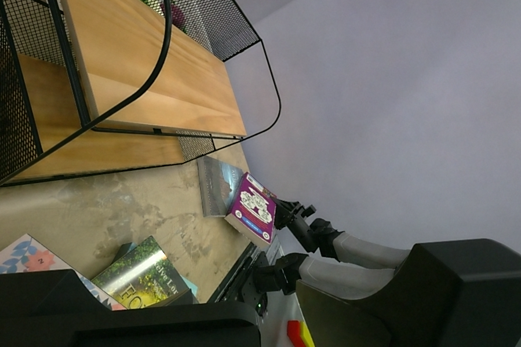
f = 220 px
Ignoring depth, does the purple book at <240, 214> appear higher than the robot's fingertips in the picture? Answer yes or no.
yes
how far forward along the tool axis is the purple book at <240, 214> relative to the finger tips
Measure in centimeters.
about 35.9 cm
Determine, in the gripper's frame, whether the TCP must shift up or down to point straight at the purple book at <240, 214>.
down
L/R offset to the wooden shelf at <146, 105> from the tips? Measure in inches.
left 3.3 in
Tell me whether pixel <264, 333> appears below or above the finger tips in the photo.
below
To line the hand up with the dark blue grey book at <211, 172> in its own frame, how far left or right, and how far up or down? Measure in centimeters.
left 5.5 cm, then down 8.4 cm
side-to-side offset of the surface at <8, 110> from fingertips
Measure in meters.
left 0.207 m
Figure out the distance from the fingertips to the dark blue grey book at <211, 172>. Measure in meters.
about 0.410 m
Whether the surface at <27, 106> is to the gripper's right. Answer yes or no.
no
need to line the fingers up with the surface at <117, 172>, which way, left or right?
left
